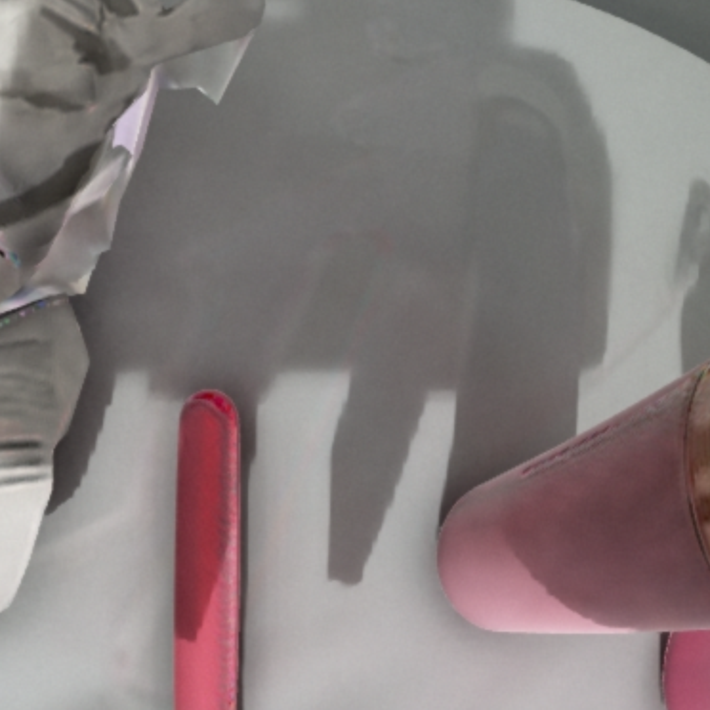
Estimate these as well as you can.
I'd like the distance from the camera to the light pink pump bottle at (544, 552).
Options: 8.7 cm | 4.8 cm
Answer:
8.7 cm
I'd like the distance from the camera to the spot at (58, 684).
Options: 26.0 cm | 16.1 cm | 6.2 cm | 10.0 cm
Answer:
10.0 cm
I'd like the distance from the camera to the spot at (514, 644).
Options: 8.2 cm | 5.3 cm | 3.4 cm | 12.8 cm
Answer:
12.8 cm
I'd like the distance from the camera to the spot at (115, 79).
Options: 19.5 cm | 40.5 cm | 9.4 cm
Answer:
9.4 cm
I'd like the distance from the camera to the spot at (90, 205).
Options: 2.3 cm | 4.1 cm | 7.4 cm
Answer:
7.4 cm
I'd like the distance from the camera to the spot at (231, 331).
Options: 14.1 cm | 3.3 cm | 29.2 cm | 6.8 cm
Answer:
14.1 cm
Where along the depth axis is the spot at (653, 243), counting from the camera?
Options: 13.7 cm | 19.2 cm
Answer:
19.2 cm
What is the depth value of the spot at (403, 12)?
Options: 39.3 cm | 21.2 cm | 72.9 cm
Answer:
21.2 cm
